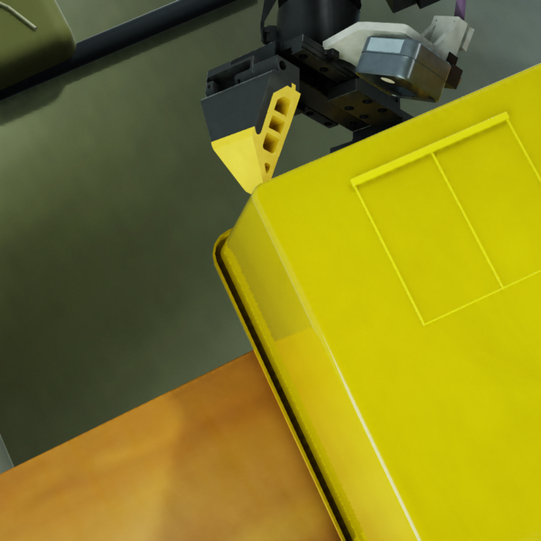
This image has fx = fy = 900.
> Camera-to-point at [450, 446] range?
The estimated depth of the point at [450, 446] from the camera is 41.8 cm.
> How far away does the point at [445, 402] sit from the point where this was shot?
The range from the camera to the point at [445, 402] is 42.3 cm.
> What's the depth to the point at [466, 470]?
The camera's distance to the point at [466, 470] comes out to 41.6 cm.
